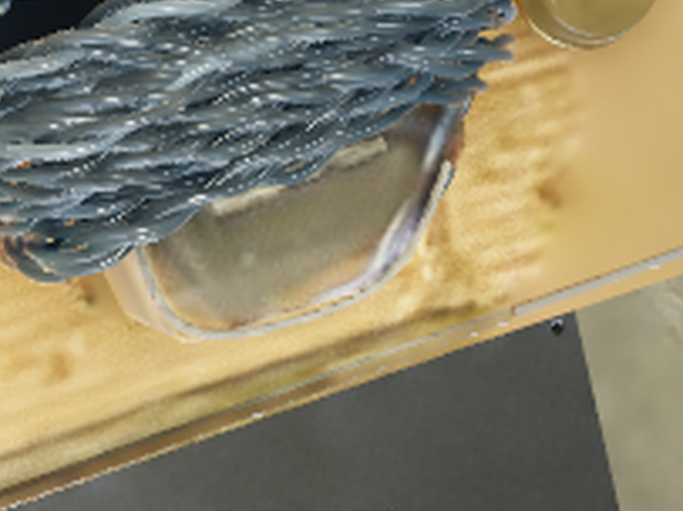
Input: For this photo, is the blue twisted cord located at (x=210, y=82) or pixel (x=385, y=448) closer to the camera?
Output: The blue twisted cord located at (x=210, y=82).
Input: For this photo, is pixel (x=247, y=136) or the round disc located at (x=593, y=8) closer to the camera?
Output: Pixel (x=247, y=136).
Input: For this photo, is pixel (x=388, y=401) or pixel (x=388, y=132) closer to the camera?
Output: Pixel (x=388, y=132).
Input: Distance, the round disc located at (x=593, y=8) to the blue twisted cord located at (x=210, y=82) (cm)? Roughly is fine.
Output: 15 cm.
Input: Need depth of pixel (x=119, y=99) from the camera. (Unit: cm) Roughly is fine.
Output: 38 cm.
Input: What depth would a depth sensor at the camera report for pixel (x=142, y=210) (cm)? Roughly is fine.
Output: 40 cm.
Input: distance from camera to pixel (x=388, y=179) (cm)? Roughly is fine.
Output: 44 cm.
